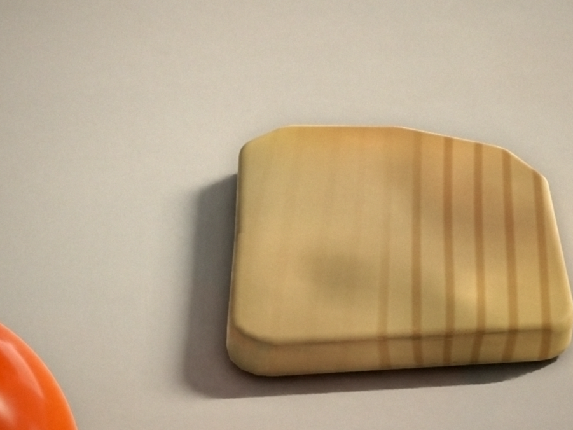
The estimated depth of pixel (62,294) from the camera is 37.8 cm.
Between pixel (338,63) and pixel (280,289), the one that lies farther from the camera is pixel (338,63).
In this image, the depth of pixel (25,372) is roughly 28.9 cm.
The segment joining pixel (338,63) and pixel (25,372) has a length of 18.0 cm.
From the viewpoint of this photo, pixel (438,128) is 43.4 cm away.
